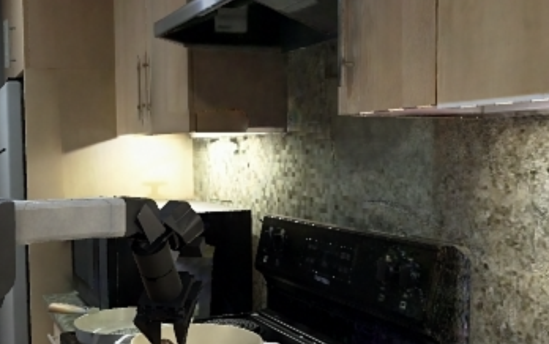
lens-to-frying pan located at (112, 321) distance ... 1.8 m.
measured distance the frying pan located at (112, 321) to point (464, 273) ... 0.9 m.
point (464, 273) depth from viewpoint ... 1.4 m.
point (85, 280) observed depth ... 2.3 m.
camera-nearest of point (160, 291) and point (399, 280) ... Point (160, 291).
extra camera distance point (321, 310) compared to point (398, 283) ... 0.4 m.
